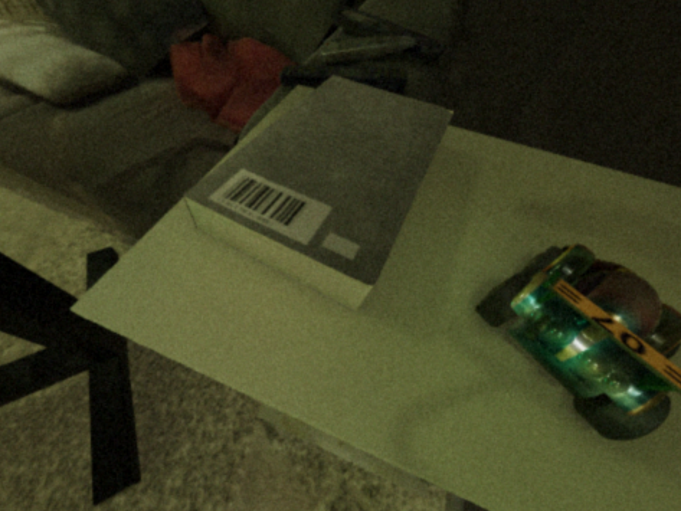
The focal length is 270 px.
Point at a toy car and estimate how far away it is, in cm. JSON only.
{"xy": [603, 304], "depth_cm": 10.6}
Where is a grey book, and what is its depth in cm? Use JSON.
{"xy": [308, 163], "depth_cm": 16.1}
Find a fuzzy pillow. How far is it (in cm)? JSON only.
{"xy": [26, 66], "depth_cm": 80.3}
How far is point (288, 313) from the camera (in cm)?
13.7
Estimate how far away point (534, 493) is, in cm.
10.3
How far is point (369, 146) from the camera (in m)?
0.175
